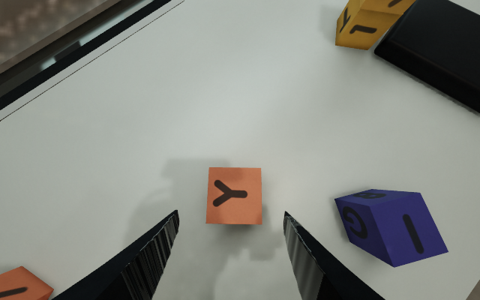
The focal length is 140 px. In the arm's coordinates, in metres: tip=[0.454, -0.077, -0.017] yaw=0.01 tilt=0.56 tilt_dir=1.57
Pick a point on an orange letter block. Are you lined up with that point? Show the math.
Orange letter block: at (226, 187)
Going straight down, the gripper lands at: (232, 210)
Gap right in the image ≈ -0.006 m
Gap up in the image ≈ 0.019 m
Image right, in the arm's axes = (cos(yaw), sin(yaw)) = (cos(0.01), sin(0.01)) = (1.000, 0.010)
Image up, in the arm's axes = (-sin(yaw), cos(yaw)) = (-0.010, 1.000)
Move = gap right · image right + gap up · image up = -0.006 · (1.000, 0.010) + 0.019 · (-0.010, 1.000) = (-0.006, 0.019) m
Goal = tip + move = (0.454, -0.077) + (-0.006, 0.019) = (0.448, -0.058) m
Length of the move = √((-0.006)² + 0.019²) = 0.01992 m
Lined up (within 0.02 m)? 0.01992 < 0.02, so yes
